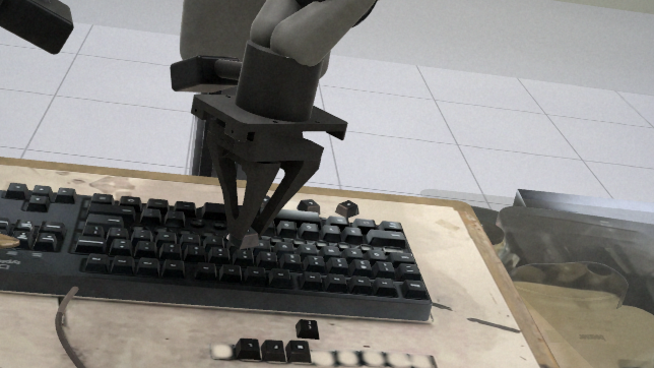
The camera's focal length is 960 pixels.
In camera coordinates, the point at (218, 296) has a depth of 72 cm.
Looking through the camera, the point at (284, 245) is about 78 cm away.
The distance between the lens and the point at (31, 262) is 71 cm.
